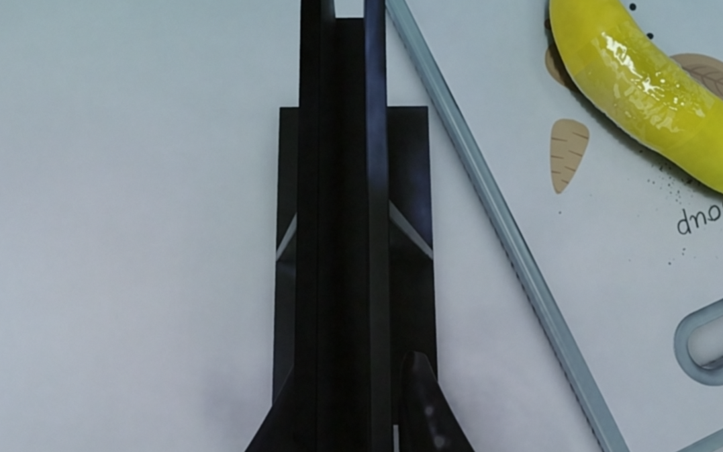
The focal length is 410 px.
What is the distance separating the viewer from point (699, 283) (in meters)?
0.228

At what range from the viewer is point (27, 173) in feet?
0.813

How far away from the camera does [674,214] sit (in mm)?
234

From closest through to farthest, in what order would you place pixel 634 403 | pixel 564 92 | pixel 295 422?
pixel 295 422
pixel 634 403
pixel 564 92

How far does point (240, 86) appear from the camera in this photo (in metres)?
0.259

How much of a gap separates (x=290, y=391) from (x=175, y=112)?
222mm

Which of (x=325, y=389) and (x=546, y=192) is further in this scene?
(x=546, y=192)

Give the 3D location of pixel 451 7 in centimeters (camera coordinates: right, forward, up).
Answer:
(5.6, 25.7, 13.6)

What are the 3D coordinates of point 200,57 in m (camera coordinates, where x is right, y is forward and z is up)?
(-0.103, 0.262, 0.107)

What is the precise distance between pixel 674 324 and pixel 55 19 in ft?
1.373

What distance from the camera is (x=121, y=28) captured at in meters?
0.265

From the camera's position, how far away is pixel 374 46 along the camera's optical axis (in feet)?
0.297

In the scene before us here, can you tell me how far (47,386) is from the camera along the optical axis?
0.226 metres

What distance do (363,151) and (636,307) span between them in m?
0.189

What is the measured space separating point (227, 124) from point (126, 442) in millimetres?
192

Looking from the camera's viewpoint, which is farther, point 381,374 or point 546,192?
point 546,192

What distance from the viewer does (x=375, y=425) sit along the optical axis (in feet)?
0.249

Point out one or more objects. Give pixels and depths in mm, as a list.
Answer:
- yellow banana [675,131]: 211 mm
- black knife stand [327,273]: 104 mm
